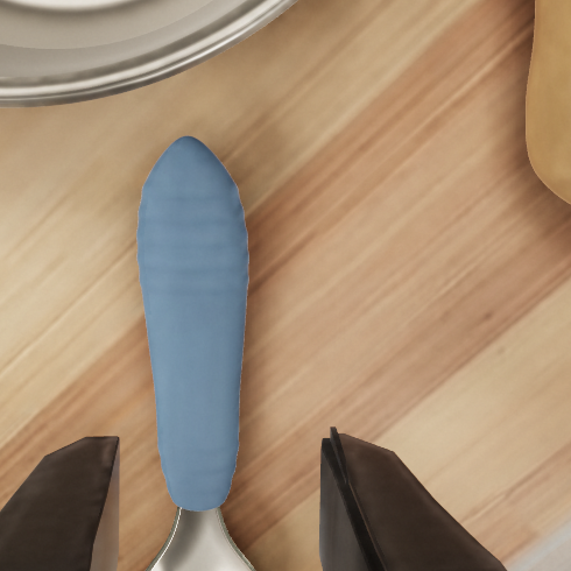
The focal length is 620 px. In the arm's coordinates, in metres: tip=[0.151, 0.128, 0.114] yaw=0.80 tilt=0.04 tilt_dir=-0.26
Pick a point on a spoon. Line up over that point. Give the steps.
Spoon: at (182, 297)
Where the gripper would land: (216, 403)
Offset right in the image ~ -0.007 m
Offset up in the image ~ 0.026 m
Image right, in the arm's axes = (cos(yaw), sin(yaw)) = (cos(0.80), sin(0.80)) = (0.697, 0.717)
Image up, in the arm's axes = (-sin(yaw), cos(yaw)) = (-0.717, 0.697)
Move = offset right * image right + offset up * image up = -0.007 * (0.697, 0.717) + 0.026 * (-0.717, 0.697) = (-0.024, 0.013) m
Goal = tip + move = (0.151, 0.128) + (-0.024, 0.013) = (0.127, 0.141) m
Length of the move = sqrt((-0.024)**2 + 0.013**2) = 0.027 m
Lined up before moving (within 0.02 m)? 0.027 >= 0.02, so no
